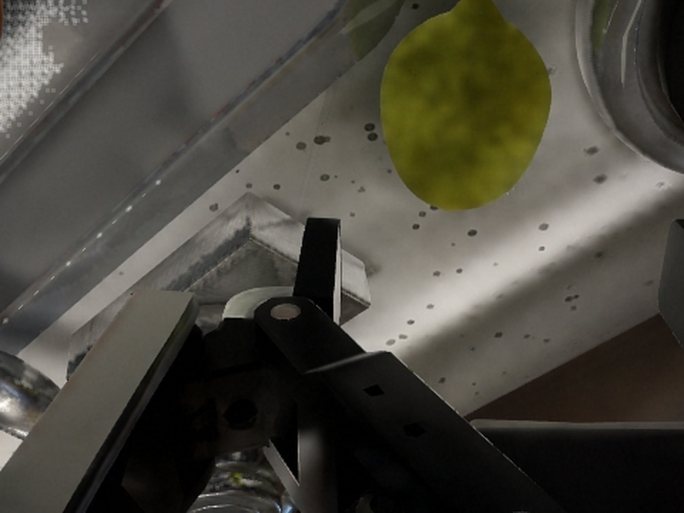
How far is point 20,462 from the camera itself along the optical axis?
0.282 ft

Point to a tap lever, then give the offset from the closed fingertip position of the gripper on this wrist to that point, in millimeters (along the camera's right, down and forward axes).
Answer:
[0,381], offset (-135, 41, 61)

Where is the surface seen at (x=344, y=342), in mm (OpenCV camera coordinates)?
(0, 12, 113)

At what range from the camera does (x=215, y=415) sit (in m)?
0.12

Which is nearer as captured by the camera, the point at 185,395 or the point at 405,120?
the point at 185,395

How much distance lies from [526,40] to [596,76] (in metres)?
0.03

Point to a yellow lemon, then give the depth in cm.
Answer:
[469,154], 17.1 cm

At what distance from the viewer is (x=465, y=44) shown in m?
0.16

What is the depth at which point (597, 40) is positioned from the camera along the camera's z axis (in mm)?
188

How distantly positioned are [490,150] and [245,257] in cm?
8.1

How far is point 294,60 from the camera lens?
191 mm

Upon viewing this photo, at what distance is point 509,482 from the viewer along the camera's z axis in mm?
81

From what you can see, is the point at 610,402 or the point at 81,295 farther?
the point at 610,402

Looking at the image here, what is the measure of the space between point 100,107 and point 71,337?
0.08 meters

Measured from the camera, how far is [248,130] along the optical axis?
0.679 feet

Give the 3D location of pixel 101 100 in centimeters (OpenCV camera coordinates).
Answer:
(-7.8, -5.1, 25.8)

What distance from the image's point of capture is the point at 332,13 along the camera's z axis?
184 mm

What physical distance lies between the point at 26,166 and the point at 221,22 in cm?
10.7

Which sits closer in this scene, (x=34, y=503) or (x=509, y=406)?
(x=34, y=503)
